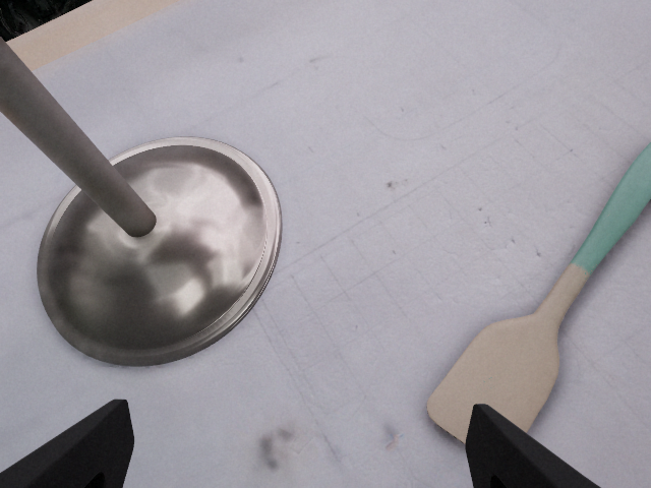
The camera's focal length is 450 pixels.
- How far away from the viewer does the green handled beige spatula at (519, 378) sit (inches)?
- Roughly 8.2 in from the viewpoint.
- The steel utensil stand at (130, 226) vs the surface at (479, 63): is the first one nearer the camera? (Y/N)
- Y
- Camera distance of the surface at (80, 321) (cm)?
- Close to 24.7 cm.
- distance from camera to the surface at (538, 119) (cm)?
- About 28.1 cm from the camera.
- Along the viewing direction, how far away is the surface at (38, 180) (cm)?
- Maybe 30.7 cm.
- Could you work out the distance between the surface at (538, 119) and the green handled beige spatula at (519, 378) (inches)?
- Around 6.4 in, point to point.
